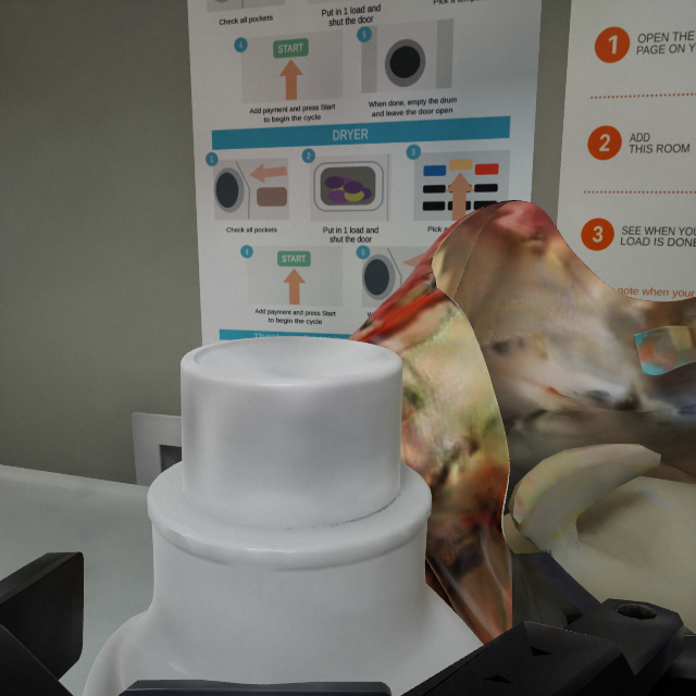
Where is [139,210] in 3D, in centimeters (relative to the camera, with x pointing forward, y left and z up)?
(88.1, 26.8, 17.7)

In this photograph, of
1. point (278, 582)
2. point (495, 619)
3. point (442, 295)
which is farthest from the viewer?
point (442, 295)

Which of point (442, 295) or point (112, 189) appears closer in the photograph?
point (442, 295)

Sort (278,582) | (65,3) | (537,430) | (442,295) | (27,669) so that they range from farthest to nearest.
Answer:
(65,3) → (537,430) → (442,295) → (278,582) → (27,669)

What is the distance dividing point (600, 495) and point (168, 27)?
0.740 metres

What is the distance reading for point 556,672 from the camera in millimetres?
67

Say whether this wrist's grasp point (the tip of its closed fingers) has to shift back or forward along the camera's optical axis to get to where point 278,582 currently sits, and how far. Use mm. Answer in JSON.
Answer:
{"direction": "back", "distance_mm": 33}

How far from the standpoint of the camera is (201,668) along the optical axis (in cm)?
12.5

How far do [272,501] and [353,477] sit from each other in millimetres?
16

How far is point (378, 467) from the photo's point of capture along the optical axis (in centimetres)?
13.1

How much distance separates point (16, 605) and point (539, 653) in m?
0.083

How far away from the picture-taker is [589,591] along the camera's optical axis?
1.170 ft

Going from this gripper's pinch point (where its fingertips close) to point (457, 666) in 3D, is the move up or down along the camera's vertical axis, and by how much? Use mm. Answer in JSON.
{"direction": "up", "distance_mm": 20}

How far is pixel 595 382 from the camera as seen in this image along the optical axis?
475mm

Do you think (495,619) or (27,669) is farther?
(495,619)

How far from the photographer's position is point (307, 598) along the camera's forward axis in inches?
4.74

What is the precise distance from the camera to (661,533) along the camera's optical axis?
35.9 cm

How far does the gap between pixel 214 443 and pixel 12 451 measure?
1.021 meters

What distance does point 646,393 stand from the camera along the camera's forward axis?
46.5 cm

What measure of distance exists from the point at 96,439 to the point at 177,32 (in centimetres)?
55.2

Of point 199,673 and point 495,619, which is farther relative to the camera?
point 495,619

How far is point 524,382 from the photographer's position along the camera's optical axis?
52.7cm

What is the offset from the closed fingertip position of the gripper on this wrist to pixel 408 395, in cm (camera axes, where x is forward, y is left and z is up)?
(19.0, -4.0, 2.8)

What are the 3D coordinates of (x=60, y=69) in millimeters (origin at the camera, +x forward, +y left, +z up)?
(874, 367, 355)

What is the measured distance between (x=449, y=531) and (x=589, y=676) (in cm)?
26.4

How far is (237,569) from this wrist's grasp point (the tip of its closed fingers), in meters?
0.036

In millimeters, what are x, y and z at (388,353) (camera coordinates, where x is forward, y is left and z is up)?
(145, -9, -1)
